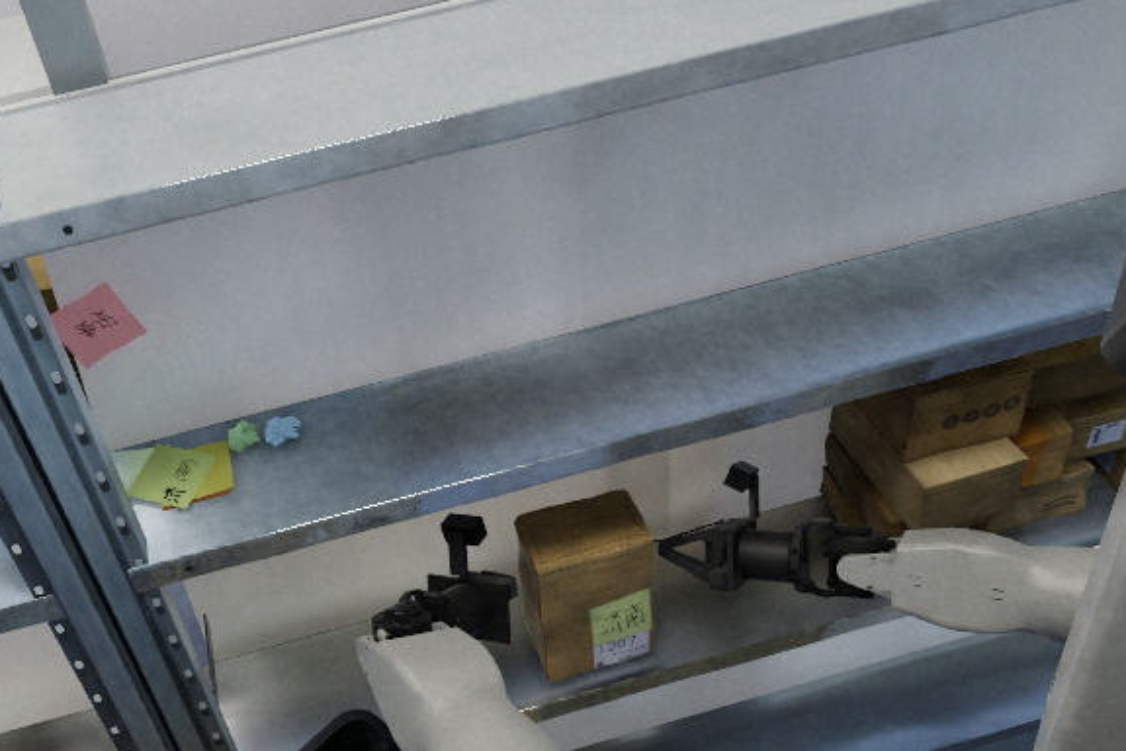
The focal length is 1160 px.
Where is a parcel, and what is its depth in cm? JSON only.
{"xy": [956, 482], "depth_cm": 132.1}
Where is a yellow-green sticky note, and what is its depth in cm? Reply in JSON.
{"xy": [174, 485], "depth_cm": 119.1}
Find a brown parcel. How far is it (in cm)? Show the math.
Pixel: (583, 564)
Edge pixels: (524, 601), (654, 569)
Size in pixels = √((654 − 524)² + (601 − 569)²) = 134 px
True size ≈ 16.2 cm
Distance from the camera = focal length × true size ÷ size in pixels = 1160 × 16.2 ÷ 134 = 140.2 cm
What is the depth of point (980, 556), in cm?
115.8
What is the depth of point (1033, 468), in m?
1.413
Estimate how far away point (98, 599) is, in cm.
115.6
